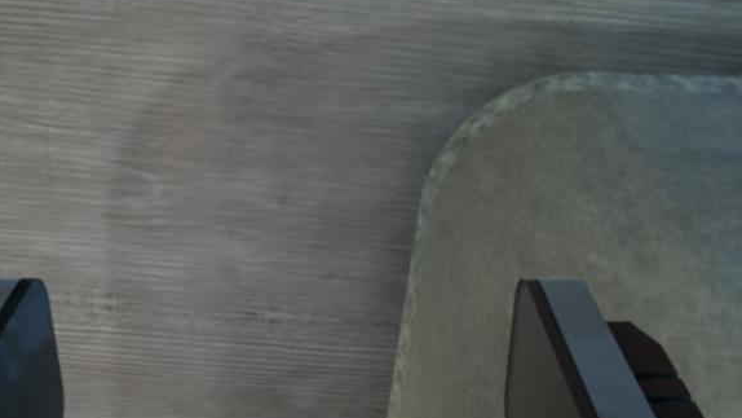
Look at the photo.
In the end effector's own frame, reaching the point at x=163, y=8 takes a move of 82 millimeters left, 54 millimeters down and 426 millimeters forward.
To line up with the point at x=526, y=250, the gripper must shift right.
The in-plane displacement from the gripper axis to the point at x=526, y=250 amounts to 73 millimeters right and 84 millimeters down.
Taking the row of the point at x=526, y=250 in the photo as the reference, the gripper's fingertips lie below it.
